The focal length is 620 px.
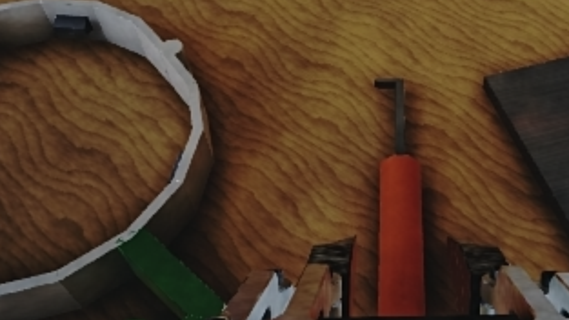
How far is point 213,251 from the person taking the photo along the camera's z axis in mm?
265

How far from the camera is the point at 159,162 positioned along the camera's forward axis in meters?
0.295

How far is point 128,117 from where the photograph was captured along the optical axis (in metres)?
0.312

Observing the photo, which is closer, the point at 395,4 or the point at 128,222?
the point at 128,222

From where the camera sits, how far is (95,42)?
0.345 m

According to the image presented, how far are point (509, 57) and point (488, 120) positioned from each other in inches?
1.83

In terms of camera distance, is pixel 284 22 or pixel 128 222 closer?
pixel 128 222

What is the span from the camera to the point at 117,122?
12.24 inches

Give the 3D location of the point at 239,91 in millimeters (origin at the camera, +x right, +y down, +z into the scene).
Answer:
(-21, -34, 315)

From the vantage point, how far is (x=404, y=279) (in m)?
0.229

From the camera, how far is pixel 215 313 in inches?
8.82

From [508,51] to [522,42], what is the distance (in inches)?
0.45

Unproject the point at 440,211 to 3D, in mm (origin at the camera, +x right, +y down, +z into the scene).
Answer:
(67, 22, 263)

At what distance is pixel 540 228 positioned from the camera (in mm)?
252

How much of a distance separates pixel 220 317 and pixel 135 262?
12.4 centimetres

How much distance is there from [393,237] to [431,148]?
6.1cm
